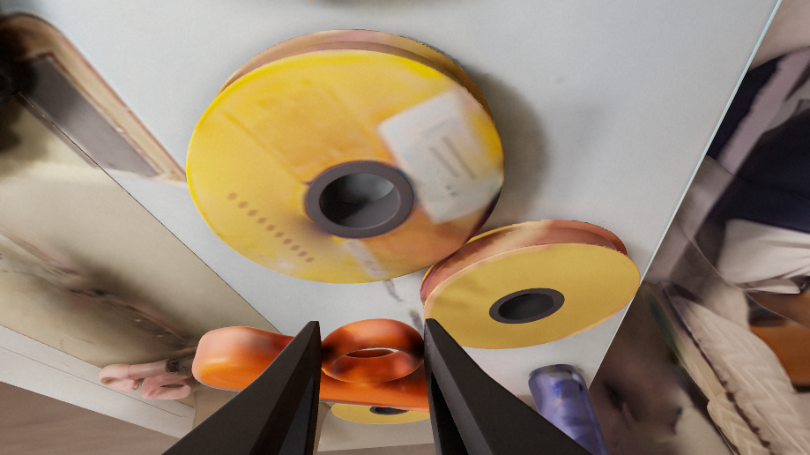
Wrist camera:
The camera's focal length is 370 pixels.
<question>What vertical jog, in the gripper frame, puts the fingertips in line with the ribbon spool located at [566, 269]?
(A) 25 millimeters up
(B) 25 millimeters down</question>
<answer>(B) 25 millimeters down</answer>
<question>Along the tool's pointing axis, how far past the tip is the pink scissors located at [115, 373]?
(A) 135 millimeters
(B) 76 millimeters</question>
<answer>(A) 135 millimeters</answer>
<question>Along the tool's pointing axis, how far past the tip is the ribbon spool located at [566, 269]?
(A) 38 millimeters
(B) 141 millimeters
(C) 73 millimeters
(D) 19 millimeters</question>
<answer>(C) 73 millimeters</answer>
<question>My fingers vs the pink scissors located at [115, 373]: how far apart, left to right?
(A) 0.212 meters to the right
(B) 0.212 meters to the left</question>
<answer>(B) 0.212 meters to the left</answer>
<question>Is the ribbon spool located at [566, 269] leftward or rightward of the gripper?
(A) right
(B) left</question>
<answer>(A) right</answer>
